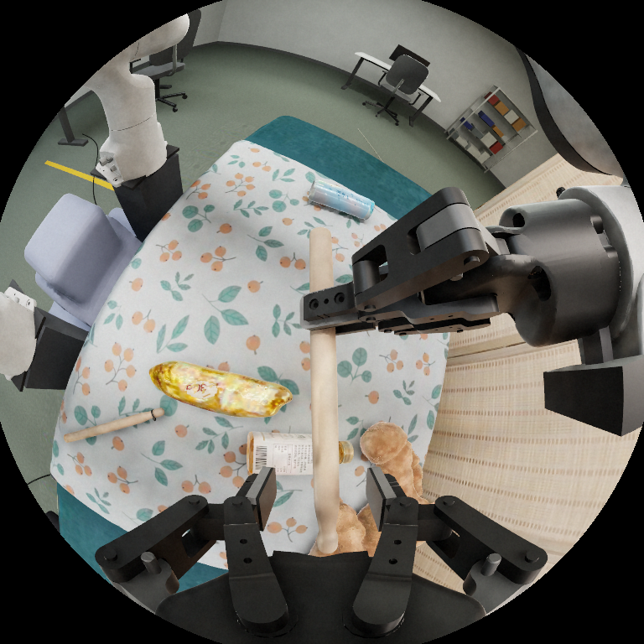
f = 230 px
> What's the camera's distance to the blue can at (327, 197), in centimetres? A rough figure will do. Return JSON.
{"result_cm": 46}
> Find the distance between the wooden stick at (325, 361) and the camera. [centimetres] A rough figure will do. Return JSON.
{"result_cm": 13}
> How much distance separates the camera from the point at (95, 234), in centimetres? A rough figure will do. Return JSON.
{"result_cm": 32}
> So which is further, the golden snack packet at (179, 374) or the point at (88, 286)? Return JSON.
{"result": "point at (88, 286)"}
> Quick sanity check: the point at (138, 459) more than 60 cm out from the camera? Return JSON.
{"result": false}
